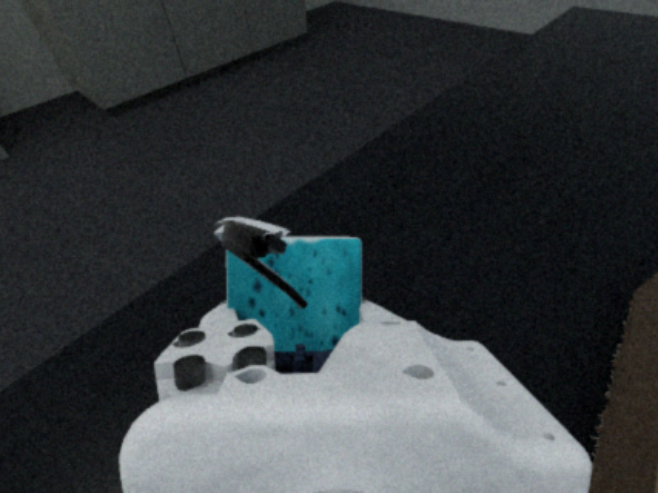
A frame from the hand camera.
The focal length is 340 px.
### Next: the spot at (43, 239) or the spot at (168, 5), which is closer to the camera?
spot at (43, 239)

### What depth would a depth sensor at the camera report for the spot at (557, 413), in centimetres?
19.8

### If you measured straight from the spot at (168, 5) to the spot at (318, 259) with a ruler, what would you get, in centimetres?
176.0

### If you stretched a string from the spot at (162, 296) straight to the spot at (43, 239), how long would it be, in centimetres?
98.6

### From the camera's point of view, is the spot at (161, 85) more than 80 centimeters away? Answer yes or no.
yes

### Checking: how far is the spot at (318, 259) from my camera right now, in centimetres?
12.2

